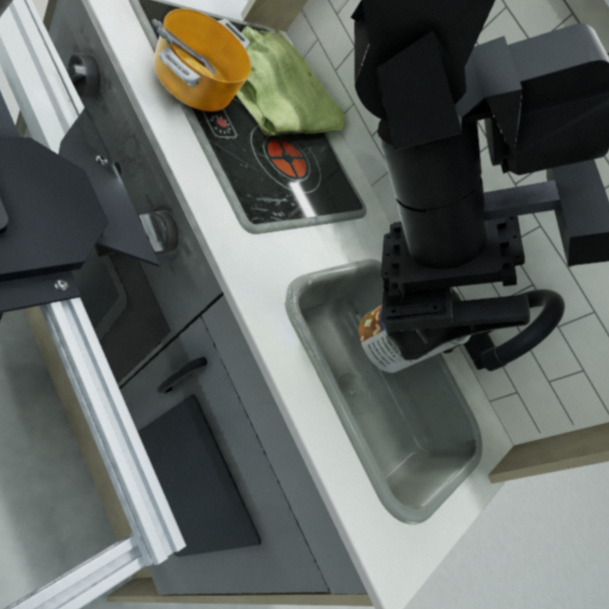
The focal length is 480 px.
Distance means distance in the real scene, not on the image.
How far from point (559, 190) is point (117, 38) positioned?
0.40 metres

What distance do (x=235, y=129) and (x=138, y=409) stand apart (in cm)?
34.2

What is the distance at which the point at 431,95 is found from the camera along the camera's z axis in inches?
9.17

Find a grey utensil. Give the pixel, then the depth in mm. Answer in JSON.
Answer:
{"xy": [158, 24], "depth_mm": 397}

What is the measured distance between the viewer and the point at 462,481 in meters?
0.46

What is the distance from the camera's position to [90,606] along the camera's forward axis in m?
0.81

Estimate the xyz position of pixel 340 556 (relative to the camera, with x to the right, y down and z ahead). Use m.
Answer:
(0.029, 0.204, 0.386)

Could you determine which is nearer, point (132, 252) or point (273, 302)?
point (132, 252)

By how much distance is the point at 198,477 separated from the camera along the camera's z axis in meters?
0.51

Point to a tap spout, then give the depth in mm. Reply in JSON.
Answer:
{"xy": [507, 349], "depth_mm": 411}

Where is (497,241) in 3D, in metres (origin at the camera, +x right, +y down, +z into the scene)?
(0.137, -0.044, 0.344)

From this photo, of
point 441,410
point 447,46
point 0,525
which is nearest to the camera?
point 447,46

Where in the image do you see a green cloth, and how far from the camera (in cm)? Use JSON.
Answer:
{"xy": [275, 66], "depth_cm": 55.3}

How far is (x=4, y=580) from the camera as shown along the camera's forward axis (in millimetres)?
753

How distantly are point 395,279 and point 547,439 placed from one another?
301 mm

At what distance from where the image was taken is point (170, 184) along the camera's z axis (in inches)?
16.57

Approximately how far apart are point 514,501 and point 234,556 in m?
1.46

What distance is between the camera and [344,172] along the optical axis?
0.58 metres

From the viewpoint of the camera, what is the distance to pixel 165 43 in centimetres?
42.0

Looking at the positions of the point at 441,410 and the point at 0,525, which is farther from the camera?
the point at 0,525
